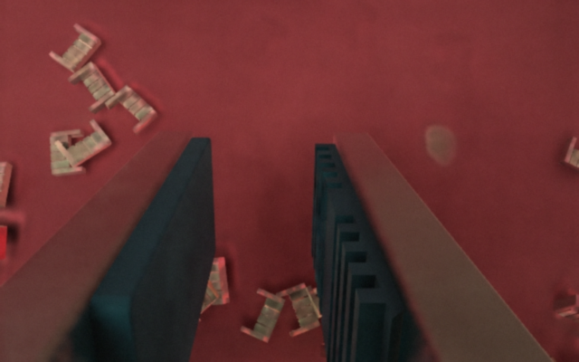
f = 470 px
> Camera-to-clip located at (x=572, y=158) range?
134 millimetres
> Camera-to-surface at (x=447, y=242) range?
42 millimetres
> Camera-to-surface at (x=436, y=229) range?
45 millimetres
